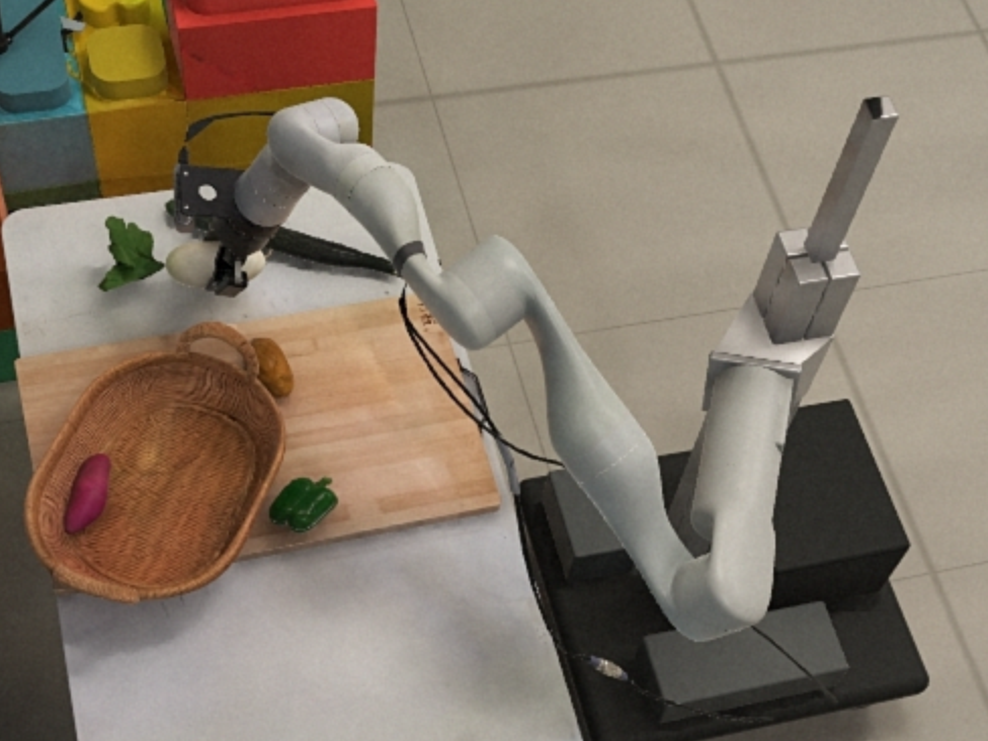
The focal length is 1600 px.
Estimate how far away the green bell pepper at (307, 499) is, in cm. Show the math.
True size ≈ 9.1 cm
Opposite edges: (278, 526), (331, 478)
Apparent size = √((331 − 278)² + (526 − 478)²) = 72 px
Depth = focal length × true size ÷ apparent size = 1600 × 9.1 ÷ 72 = 202.2 cm
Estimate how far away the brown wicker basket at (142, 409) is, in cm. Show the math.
True size ≈ 28.1 cm
Opposite edges: (71, 409), (254, 522)
Apparent size = √((254 − 71)² + (522 − 409)²) = 215 px
Depth = focal length × true size ÷ apparent size = 1600 × 28.1 ÷ 215 = 209.1 cm
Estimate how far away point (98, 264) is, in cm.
221.3
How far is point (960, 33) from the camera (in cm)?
342.1
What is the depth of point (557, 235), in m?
3.040
